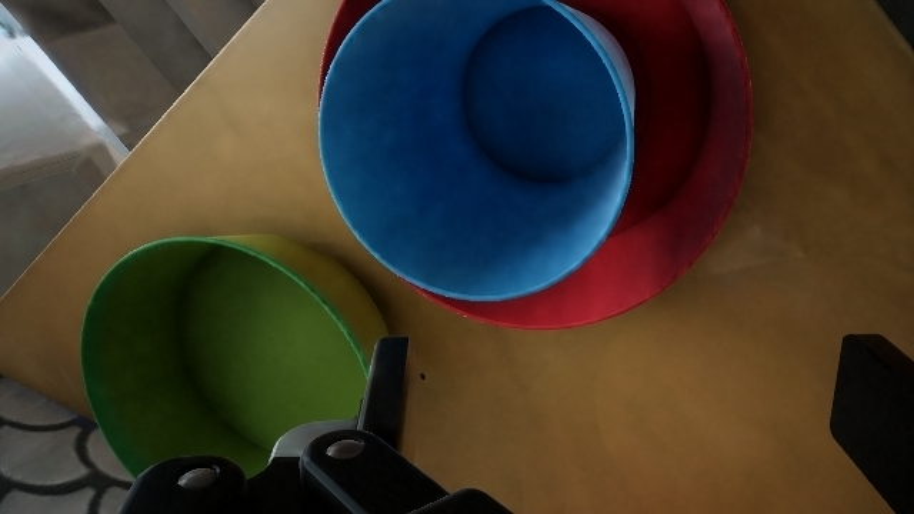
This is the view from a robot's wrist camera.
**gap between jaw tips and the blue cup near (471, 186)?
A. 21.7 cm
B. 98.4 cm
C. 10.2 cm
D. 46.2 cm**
C

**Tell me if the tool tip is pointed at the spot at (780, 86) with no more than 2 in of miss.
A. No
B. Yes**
A

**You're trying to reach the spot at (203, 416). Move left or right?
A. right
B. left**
B

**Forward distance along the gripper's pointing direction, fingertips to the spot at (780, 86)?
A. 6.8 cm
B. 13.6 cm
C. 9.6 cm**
C

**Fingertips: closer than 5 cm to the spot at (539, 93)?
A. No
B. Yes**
A

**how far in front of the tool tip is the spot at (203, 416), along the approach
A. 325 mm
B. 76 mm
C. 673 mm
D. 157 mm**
D

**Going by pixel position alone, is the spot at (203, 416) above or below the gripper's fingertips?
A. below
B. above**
A

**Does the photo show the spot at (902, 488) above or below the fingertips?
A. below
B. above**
A

